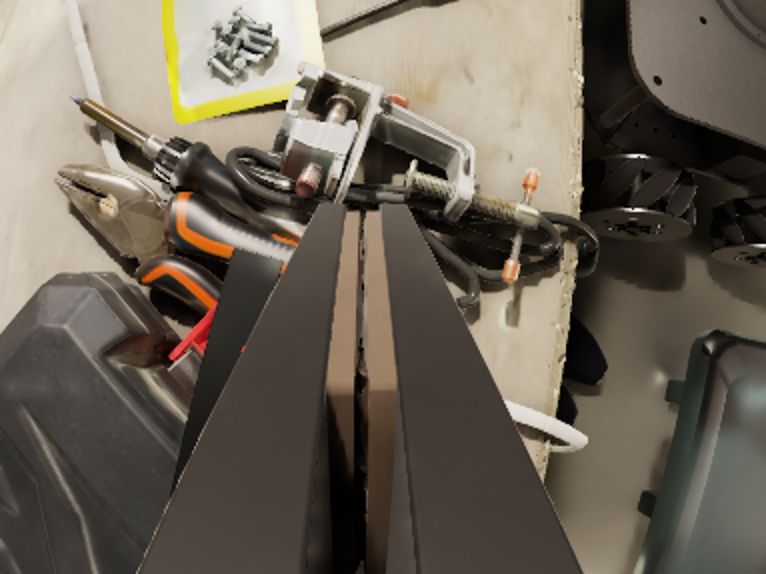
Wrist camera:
Operator: How much do the fingers need to go left or right to get in line with the white cable near (79, 43)?
Robot: left by 147 millimeters
Operator: If the jaws kept going straight ahead, would they pass within 30 millimeters of the yellow-bordered packet near (227, 63)? Answer yes or no.
Robot: no
Operator: Sideways distance, fingertips to the grey clamp near (321, 159)?
Robot: left by 16 millimeters
Operator: What's the forward offset of the white cable near (79, 43) from the fingertips along the tool axis?
Robot: 179 millimeters
Operator: Point (209, 189) within 330 millimeters of the fingers' ends? Answer yes or no.
Robot: yes
Operator: Say whether I should move up or down, in my camera's view, to point at the white cable near (79, 43).
Robot: up
Operator: What's the lateral misalignment of point (493, 223) relative to the jaws?
Robot: right by 59 millimeters
